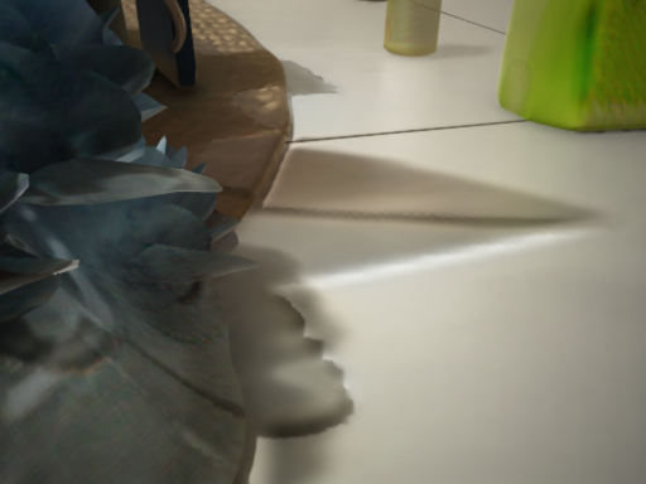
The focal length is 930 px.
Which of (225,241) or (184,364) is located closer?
(184,364)

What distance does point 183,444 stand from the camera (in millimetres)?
203

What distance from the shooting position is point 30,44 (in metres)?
0.181

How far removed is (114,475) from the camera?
0.184m

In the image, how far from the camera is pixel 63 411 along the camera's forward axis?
0.604ft

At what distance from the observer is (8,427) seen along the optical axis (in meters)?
0.173

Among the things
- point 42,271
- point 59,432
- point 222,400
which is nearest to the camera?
point 42,271

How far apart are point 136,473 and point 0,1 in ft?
0.317

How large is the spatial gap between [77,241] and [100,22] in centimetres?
6.8

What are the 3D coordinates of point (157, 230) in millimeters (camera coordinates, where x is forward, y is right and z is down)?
(238, -43, -3)

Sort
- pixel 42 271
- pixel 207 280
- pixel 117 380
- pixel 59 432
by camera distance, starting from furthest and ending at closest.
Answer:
pixel 207 280
pixel 117 380
pixel 59 432
pixel 42 271

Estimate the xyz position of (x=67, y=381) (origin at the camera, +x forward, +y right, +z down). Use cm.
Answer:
(18.9, -5.2, 2.8)

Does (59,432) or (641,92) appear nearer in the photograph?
(59,432)

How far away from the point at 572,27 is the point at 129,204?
1.001 ft

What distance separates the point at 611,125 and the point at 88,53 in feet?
1.159

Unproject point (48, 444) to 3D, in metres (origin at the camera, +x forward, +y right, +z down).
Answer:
(0.177, -0.052, 0.039)

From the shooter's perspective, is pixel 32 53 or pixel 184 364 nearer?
pixel 32 53

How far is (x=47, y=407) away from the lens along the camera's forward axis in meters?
0.182

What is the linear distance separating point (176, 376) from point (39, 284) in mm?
60

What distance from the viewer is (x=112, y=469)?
0.606 ft

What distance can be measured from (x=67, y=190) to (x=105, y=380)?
0.041 meters

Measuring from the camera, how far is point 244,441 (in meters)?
0.214

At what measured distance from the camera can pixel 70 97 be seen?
184mm
